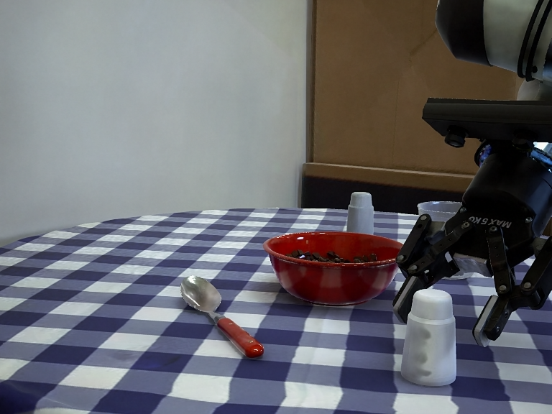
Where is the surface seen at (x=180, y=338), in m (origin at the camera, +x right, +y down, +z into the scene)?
(-0.089, 0.123, 0.680)

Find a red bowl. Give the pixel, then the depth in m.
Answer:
(313, 285), 0.761 m

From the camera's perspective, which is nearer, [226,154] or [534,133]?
[534,133]

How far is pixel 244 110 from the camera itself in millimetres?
1756

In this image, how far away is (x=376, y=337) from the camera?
69.4 cm

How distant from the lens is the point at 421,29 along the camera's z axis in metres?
1.790

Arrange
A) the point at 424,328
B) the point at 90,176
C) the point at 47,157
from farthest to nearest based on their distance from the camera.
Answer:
the point at 90,176 → the point at 47,157 → the point at 424,328

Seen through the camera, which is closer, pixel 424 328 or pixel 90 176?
pixel 424 328

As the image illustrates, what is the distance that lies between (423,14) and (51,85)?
3.091 ft

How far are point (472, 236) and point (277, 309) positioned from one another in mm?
234

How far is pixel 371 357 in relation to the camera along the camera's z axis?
0.644 metres

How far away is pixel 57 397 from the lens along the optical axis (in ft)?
1.817

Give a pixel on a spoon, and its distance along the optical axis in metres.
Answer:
(190, 292), 0.783 metres

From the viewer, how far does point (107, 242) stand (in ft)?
3.489

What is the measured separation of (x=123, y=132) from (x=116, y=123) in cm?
2.6

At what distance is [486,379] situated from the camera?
60.1cm

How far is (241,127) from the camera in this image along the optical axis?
5.762ft

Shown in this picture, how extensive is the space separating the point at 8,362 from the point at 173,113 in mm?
985

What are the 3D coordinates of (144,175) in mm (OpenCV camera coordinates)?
(-268, -64, 1493)
